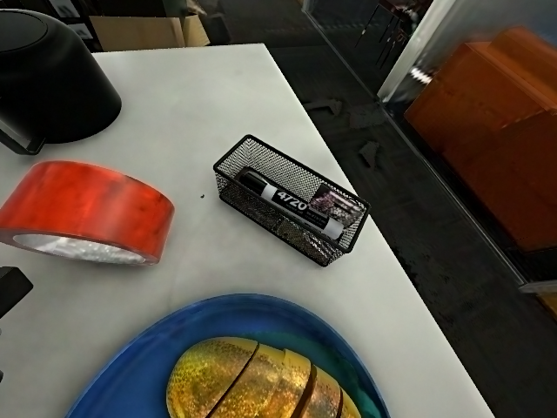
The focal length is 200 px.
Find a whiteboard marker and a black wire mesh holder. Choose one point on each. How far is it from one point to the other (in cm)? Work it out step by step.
Whiteboard marker: pixel (331, 225), depth ~ 21.2 cm
Black wire mesh holder: pixel (339, 189), depth ~ 20.2 cm
Offset across the image ~ 3.7 cm
Depth offset = 21.2 - 20.2 = 1.0 cm
Straight-line distance = sqrt(offset across the image**2 + depth offset**2) = sqrt(3.7**2 + 1.0**2) = 3.8 cm
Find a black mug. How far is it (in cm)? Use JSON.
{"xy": [78, 100], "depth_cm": 23.0}
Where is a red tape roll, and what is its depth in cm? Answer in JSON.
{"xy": [61, 214], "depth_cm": 12.0}
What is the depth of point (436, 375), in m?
0.195
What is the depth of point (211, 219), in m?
0.234
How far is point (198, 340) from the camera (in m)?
0.179
